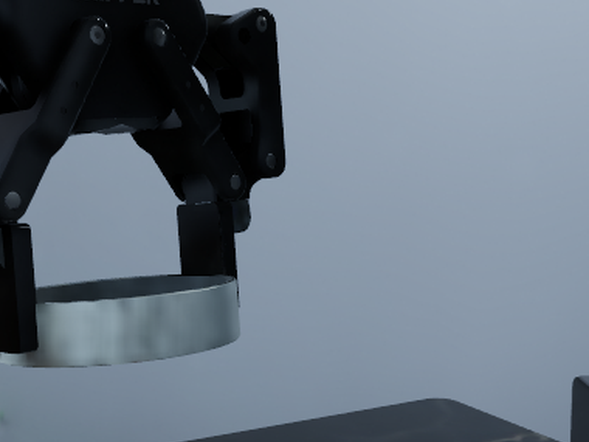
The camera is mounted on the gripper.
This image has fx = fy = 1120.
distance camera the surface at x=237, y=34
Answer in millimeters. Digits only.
380
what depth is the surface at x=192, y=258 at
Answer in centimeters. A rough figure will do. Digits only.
39
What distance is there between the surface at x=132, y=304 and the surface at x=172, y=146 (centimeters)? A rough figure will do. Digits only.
7
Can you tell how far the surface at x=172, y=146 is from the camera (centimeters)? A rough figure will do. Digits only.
37
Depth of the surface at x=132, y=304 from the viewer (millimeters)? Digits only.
319
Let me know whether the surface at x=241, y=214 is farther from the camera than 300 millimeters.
Yes
